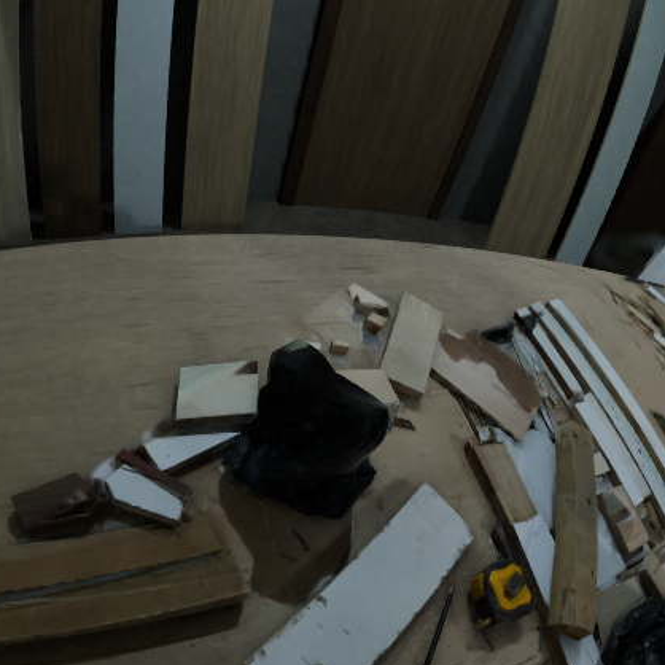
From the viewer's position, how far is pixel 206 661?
1.244 feet

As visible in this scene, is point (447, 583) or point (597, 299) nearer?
point (447, 583)

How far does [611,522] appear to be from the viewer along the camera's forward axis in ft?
2.167

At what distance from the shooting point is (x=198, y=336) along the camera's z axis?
69.7cm

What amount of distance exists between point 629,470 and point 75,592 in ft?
2.951

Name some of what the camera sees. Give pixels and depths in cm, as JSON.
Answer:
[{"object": "wide white board", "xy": [381, 579], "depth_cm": 48.3}, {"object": "black plastic bag", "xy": [654, 641], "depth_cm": 45.9}, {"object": "long white slat", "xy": [654, 446], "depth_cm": 81.6}, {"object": "wooden batten", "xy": [45, 627], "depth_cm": 32.4}]

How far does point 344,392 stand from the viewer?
20.95 inches

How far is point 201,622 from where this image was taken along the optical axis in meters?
0.407

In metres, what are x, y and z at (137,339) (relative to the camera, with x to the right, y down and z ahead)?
(-0.279, 0.005, 0.659)

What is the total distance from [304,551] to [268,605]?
0.257 feet

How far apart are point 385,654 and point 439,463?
283 millimetres

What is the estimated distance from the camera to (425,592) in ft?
1.601

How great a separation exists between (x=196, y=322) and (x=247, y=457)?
10.37 inches

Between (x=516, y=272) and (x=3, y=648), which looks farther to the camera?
(x=516, y=272)

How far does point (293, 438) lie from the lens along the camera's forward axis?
517mm

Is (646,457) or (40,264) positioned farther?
(646,457)

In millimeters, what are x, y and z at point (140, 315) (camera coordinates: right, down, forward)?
(-288, -32, 697)

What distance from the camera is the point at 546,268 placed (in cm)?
128.3
